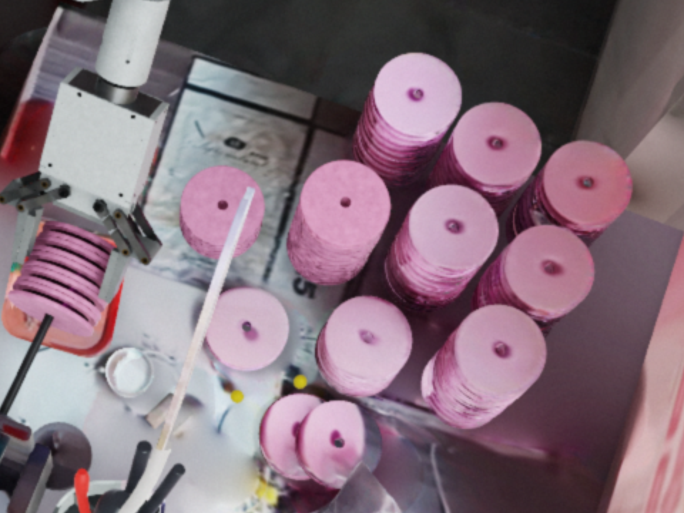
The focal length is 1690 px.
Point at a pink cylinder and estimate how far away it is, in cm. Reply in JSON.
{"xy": [512, 379], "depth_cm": 159.8}
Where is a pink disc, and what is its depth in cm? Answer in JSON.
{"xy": [248, 309], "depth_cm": 176.9}
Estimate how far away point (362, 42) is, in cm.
252.5
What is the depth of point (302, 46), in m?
2.519
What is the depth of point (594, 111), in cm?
235.6
